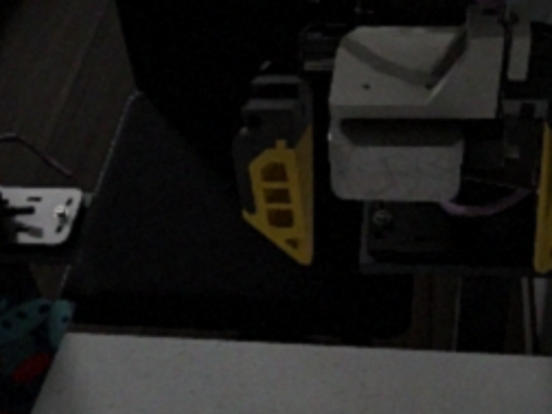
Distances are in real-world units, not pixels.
1. How far does the point at [152, 318] sit from the point at [524, 47]? Round it.
0.96 metres
2. Checking: how far is the point at [397, 119] from my camera right now? Round it.
0.31 metres
3. How far is the point at [152, 318] from me, looking through this camera? Round it.
1.19 metres
4. From where this photo was taken, how far away is the point at [178, 156]? Round it.
1.37 metres
5. Say the depth of the point at [257, 303]. Round it.
1.16 metres
6. What's the camera's distance to the point at [207, 250]? Round it.
1.22 metres
